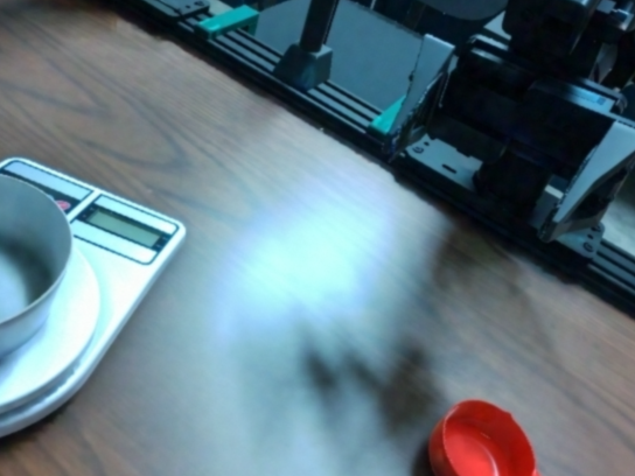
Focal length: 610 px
Do you think the point at (244,252) or the red measuring scoop seen at (492,475) is closer to the camera?
=> the red measuring scoop seen at (492,475)
For this image, is the camera closer to the point at (405,316) or not, when compared with the point at (611,104)? (Y/N)
=> N
Is it more than 200 millimetres from the camera to the point at (544,46)? (Y/N)
=> Y
The point at (604,167) or the point at (361,138), farther from camera?
=> the point at (361,138)
If I'm looking through this camera, how far away is the point at (413,364)?
=> 458 millimetres
Next, the distance between the point at (611,104) and the red measuring scoop seen at (492,475).
=> 245 millimetres
